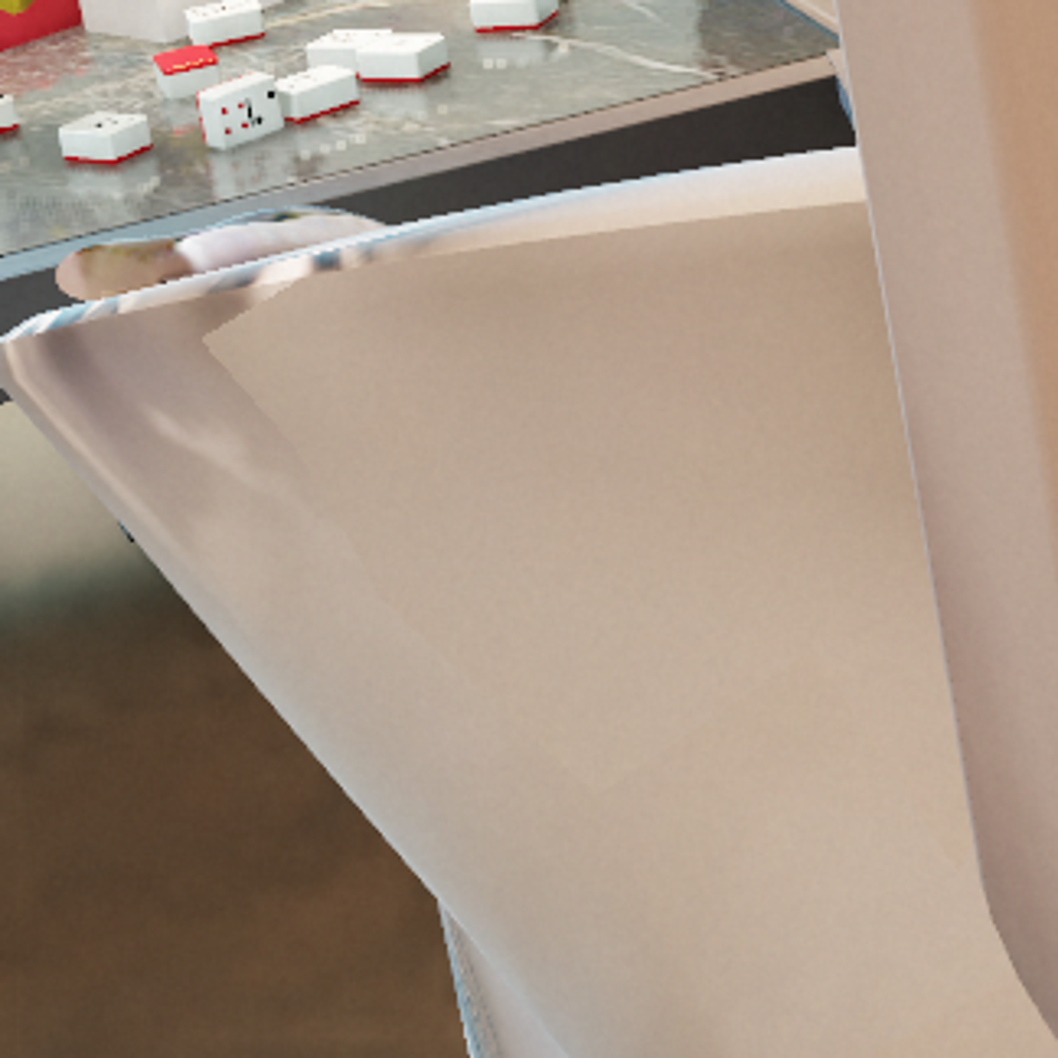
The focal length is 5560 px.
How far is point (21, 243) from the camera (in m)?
2.01
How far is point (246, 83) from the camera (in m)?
2.09
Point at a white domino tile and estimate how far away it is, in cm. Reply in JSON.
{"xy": [390, 63], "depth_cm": 214.2}
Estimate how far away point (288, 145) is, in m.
2.08
